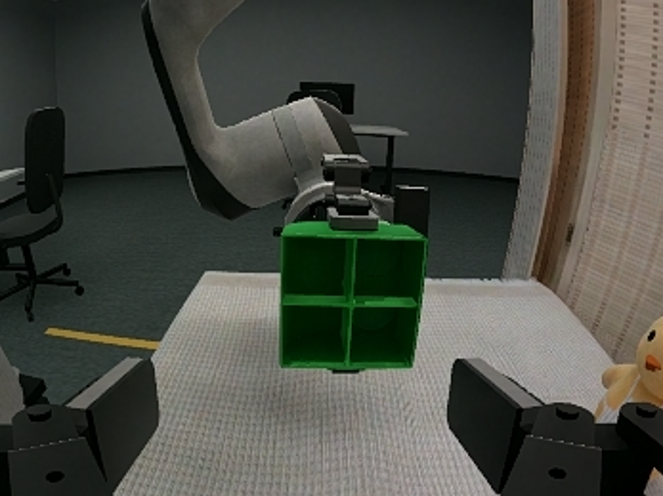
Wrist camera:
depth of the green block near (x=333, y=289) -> About 208 millimeters from the camera.
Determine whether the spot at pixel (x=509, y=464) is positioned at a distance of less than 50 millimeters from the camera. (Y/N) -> N
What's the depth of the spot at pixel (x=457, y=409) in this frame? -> The camera is 100 millimeters from the spot at pixel (x=457, y=409).
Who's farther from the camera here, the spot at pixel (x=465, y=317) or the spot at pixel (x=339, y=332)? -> The spot at pixel (x=465, y=317) is more distant.
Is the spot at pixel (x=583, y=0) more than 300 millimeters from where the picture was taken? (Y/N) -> Y
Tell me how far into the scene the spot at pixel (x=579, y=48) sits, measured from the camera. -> Depth: 698 millimeters.
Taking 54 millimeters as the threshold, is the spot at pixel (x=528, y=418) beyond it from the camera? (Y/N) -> Y
